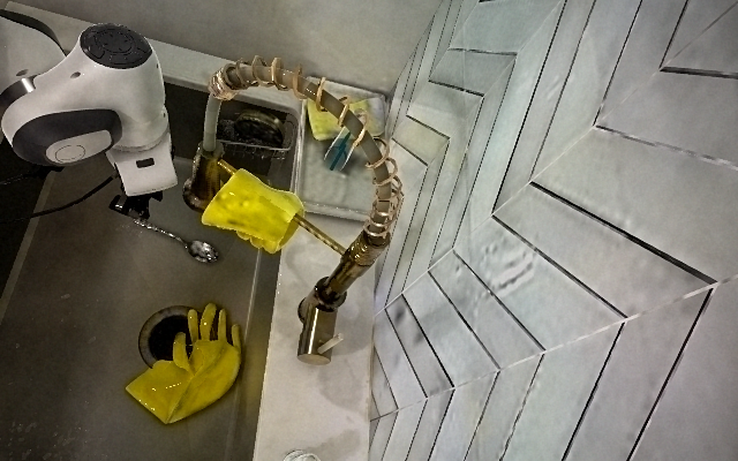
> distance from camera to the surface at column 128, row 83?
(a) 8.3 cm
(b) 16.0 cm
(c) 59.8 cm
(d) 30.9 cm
c
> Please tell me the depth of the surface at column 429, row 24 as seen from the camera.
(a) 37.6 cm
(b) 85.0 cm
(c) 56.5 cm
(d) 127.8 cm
b
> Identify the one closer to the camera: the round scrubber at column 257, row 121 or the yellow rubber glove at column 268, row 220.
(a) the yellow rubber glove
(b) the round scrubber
a
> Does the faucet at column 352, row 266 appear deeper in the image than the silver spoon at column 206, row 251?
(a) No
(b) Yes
a
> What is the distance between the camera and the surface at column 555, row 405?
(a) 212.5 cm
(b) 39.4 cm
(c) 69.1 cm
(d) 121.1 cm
b
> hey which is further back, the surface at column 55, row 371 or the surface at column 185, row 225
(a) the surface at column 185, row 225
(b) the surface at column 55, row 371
a
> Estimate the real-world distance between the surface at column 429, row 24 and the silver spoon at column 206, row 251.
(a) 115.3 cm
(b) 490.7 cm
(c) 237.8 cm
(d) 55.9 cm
d
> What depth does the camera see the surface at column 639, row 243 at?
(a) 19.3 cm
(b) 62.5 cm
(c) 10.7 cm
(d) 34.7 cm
d
